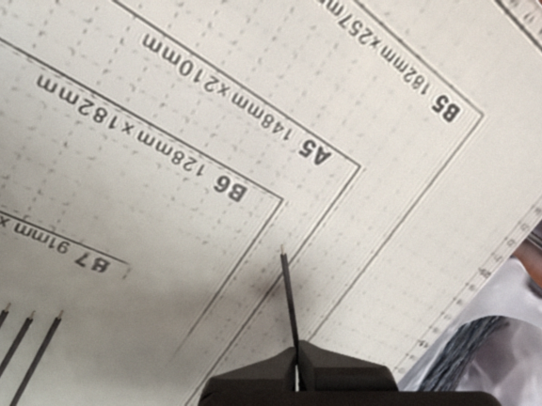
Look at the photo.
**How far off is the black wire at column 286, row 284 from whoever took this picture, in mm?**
Around 159 mm.

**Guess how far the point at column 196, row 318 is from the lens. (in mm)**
189 mm from the camera.

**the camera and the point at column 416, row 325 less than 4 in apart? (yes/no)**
no

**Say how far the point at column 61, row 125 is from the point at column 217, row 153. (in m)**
They're about 0.053 m apart.

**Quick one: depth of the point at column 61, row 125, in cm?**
14.7 cm or so.

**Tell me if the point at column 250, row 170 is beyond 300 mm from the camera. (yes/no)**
no

